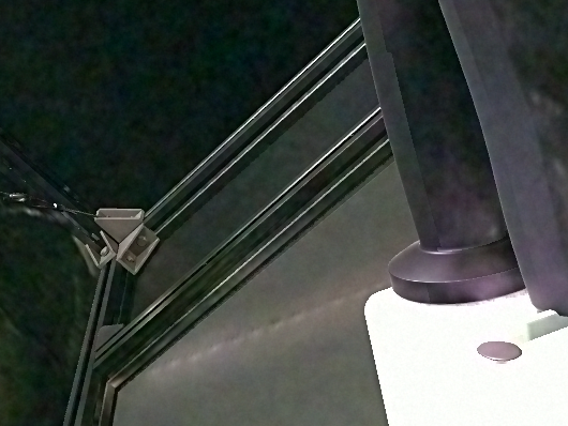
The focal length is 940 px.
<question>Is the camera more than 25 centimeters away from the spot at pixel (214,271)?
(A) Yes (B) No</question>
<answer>A</answer>
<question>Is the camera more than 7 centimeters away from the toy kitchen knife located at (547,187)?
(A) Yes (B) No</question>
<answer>A</answer>
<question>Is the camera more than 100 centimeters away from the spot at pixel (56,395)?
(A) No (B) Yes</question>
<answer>A</answer>
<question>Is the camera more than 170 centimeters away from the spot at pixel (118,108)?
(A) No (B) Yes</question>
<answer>A</answer>
